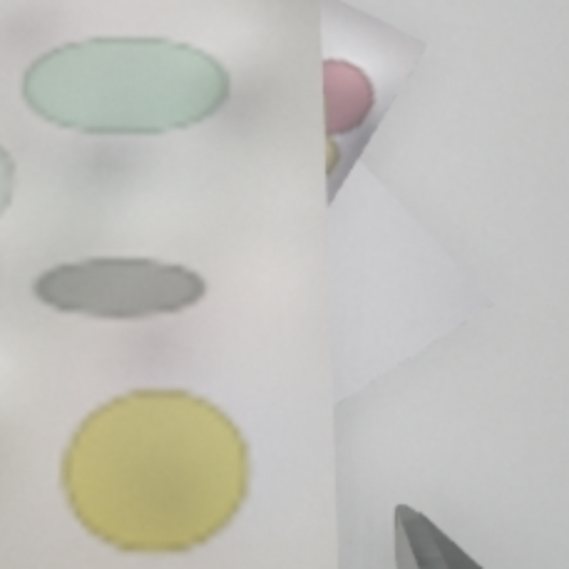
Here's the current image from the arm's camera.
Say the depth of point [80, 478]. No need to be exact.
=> ~15 centimetres
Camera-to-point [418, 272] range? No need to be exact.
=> ~16 centimetres
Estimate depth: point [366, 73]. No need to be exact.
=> ~18 centimetres
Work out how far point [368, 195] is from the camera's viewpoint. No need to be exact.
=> ~17 centimetres
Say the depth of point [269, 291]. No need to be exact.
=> ~16 centimetres
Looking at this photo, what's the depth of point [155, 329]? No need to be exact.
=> ~15 centimetres
